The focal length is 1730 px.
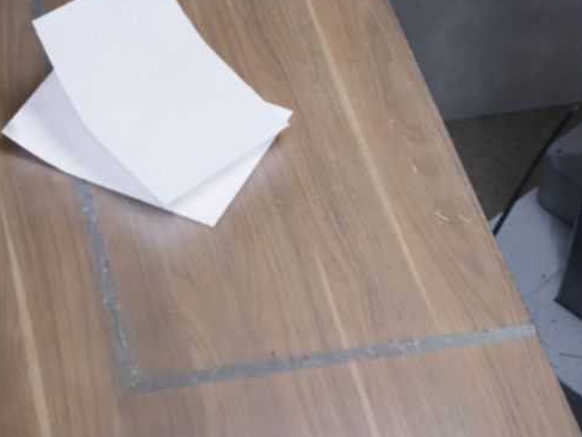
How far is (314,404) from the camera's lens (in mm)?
1868

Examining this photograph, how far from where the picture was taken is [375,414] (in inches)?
73.33

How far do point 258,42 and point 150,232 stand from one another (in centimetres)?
37.6

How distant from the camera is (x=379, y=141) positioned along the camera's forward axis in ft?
7.107

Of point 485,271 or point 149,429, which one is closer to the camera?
point 149,429

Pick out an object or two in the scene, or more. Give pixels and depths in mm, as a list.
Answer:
- white paper [97,41]: 2089 mm

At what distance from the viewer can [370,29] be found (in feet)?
7.613

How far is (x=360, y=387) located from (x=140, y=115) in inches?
17.66

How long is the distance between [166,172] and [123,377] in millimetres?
283

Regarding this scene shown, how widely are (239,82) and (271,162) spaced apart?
0.113 meters

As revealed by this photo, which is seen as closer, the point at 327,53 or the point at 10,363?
the point at 10,363

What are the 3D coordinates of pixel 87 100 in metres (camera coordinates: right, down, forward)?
(-0.243, -0.140, 2.064)

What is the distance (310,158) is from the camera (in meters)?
2.138

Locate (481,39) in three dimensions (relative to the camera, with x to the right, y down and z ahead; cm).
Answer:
(37.2, -34.9, 337.2)

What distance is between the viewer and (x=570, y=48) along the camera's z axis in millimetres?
3449

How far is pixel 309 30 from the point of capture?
231.2 centimetres

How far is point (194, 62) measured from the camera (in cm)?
215.5

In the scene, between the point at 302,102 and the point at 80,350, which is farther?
the point at 302,102
